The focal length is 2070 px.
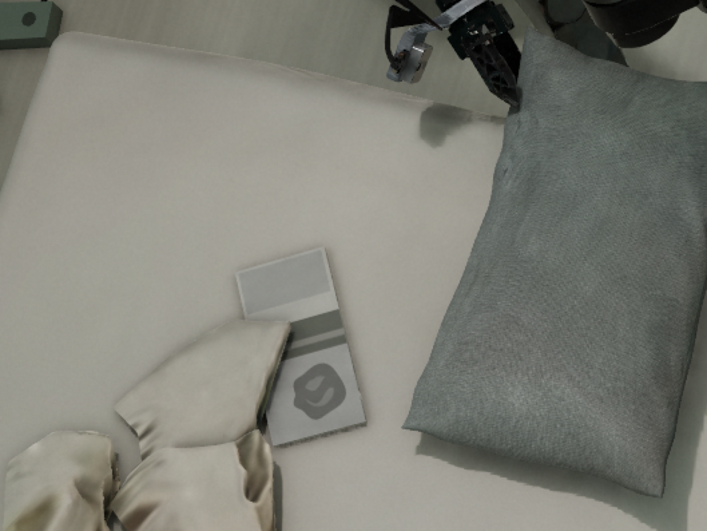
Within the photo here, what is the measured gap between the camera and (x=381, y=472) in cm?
216.7

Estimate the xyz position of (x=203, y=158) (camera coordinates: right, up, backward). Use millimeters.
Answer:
(-171, 122, -2364)

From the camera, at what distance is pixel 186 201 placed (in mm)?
2353

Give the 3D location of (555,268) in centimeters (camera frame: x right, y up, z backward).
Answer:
(19.5, -0.3, -199.8)

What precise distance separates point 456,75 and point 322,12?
0.225 m

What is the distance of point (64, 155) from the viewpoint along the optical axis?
7.990ft

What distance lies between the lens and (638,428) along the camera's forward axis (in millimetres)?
1956

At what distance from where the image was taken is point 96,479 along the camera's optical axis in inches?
87.20

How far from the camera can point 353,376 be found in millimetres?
2204

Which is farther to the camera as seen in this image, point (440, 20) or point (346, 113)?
point (346, 113)

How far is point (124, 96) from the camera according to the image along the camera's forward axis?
8.008 feet

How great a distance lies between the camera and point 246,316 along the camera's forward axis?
2267 millimetres

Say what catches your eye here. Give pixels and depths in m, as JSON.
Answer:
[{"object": "grey pillow", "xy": [519, 337], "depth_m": 2.011}, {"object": "beige crumpled cloth", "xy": [223, 392], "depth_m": 2.214}]

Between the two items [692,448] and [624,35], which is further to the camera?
[624,35]

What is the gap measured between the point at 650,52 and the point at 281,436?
80.5 cm

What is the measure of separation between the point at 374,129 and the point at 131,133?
11.86 inches

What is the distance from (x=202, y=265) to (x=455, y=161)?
30.7 cm

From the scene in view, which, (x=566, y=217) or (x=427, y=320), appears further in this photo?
(x=427, y=320)
